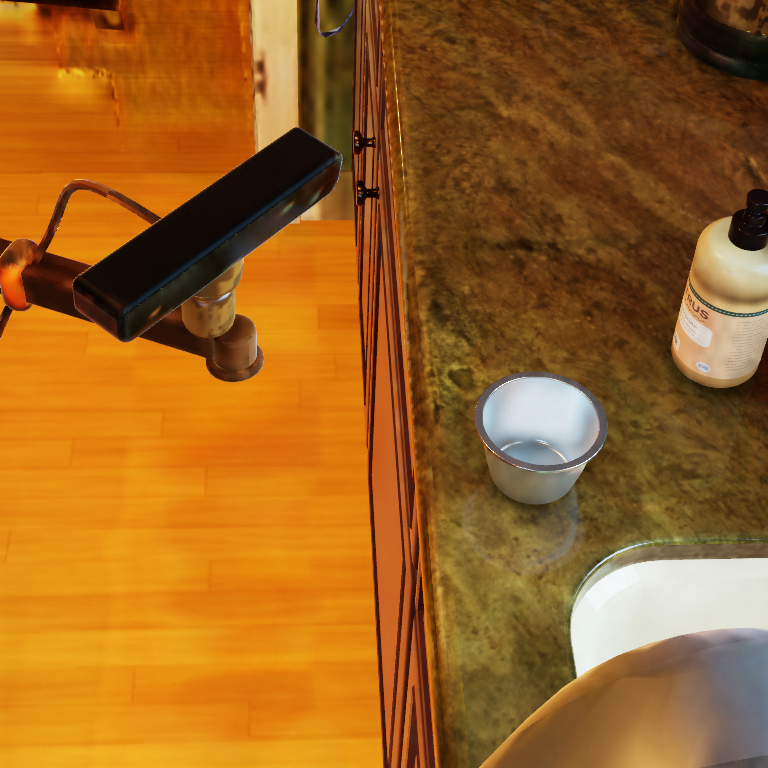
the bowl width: 8.7 cm.
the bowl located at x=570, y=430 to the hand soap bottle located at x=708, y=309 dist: 13.2 cm.
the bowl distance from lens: 104.3 cm.
